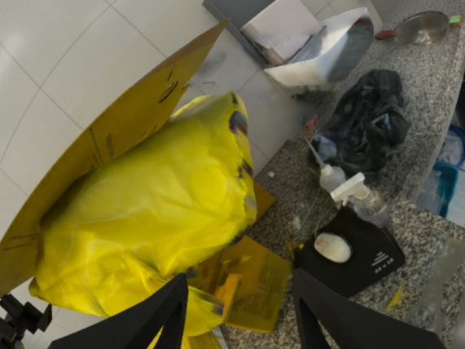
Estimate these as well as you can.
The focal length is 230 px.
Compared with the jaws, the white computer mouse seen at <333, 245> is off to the right.
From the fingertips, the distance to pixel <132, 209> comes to 0.134 m.
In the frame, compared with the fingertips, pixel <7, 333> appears lower.
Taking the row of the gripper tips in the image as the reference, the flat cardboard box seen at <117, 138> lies above it.
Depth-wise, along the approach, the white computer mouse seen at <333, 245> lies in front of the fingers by 0.257 m.
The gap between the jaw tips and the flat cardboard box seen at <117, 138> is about 0.246 m.
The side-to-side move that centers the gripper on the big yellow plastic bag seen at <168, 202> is 0.066 m left.
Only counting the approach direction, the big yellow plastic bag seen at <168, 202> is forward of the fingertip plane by 0.105 m.
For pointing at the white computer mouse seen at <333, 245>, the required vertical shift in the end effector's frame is down.
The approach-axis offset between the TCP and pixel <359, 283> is 0.180 m.
